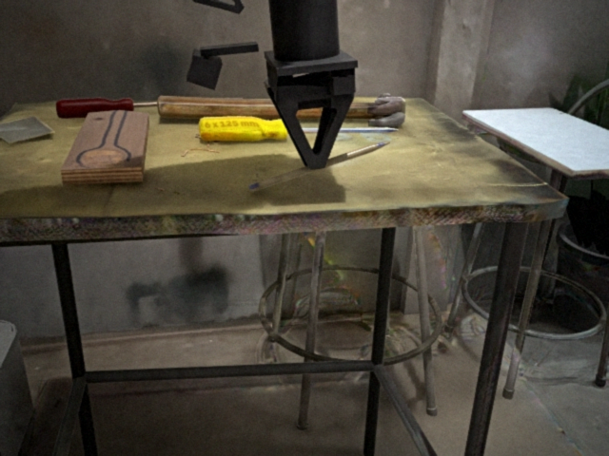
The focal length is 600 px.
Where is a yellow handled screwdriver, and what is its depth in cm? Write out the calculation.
Location: (228, 132)
Edges: (243, 117), (243, 140)
Size in the image = 140 - 117 = 23 px
True size ≈ 2.7 cm
Distance from the camera = focal length * true size / size in the image = 600 * 2.7 / 23 = 70.4 cm
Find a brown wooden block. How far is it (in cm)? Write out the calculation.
Location: (110, 156)
Edges: (72, 147), (146, 147)
Size in the image = 146 - 72 = 74 px
True size ≈ 7.4 cm
Distance from the camera = focal length * true size / size in the image = 600 * 7.4 / 74 = 60.0 cm
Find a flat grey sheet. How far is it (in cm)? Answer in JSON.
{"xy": [13, 134], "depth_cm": 67.5}
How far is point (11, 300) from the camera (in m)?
1.438
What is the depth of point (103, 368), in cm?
139.8
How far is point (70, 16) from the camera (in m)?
1.209
